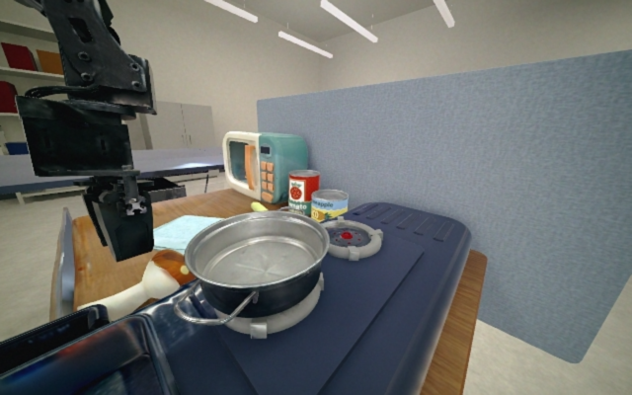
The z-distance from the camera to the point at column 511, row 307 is 30.7 cm.
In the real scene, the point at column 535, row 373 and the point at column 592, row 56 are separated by 112.2 cm, point to point.
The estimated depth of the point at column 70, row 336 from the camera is 14.2 cm.
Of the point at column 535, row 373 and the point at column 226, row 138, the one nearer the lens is the point at column 226, row 138.
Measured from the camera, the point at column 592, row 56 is 21.6 cm away.
